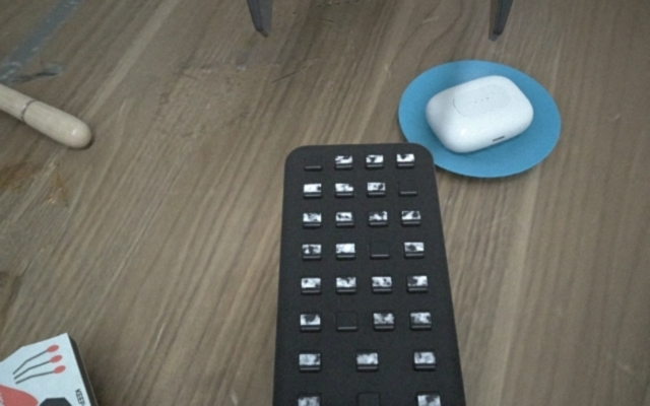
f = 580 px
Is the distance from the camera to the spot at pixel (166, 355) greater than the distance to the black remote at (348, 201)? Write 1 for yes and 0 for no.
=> 1
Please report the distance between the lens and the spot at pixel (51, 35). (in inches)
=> approx. 17.3 inches
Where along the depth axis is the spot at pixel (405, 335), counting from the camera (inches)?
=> approx. 6.4 inches
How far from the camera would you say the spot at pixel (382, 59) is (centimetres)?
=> approx. 40.6 centimetres
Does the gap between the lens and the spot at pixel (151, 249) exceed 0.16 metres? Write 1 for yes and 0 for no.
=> 1
